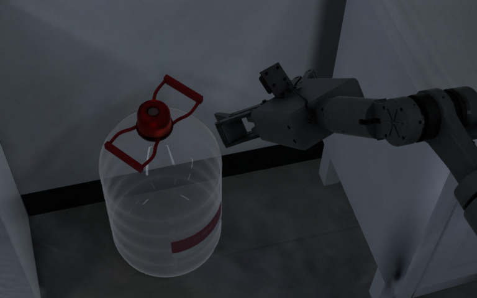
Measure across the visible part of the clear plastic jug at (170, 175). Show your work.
Actual size ≈ 26.4 cm
Edges: (102, 190), (222, 164)
Size in pixels = √((222 - 102)² + (190 - 164)²) = 123 px
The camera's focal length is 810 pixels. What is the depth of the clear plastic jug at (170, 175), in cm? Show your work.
Distance from the camera = focal length · actual size / size in pixels = 810 · 26.4 / 123 = 173.9 cm
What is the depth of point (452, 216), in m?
1.508
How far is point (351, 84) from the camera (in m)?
0.893
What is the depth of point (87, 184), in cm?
204.9
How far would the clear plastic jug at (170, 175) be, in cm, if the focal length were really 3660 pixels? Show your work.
Distance from the camera = focal length · actual size / size in pixels = 3660 · 26.4 / 123 = 785.6 cm
